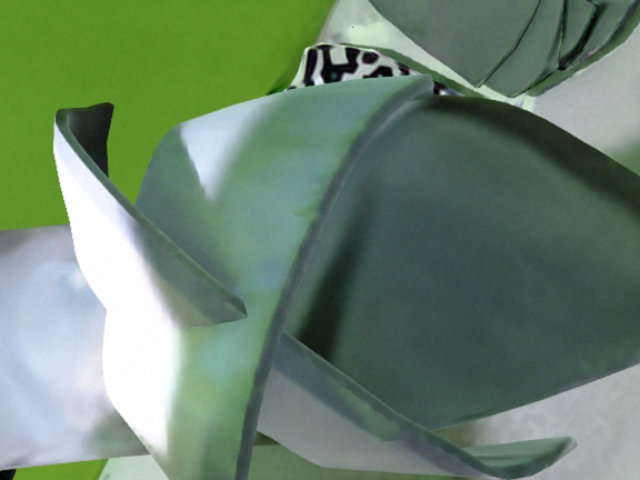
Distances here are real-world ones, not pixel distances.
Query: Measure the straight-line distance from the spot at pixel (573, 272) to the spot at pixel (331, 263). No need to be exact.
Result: 5 cm
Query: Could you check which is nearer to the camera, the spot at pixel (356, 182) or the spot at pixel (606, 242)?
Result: The spot at pixel (606, 242)
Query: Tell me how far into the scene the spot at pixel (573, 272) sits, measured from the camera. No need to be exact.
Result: 17 cm
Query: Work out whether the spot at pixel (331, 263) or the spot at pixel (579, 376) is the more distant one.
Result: The spot at pixel (331, 263)
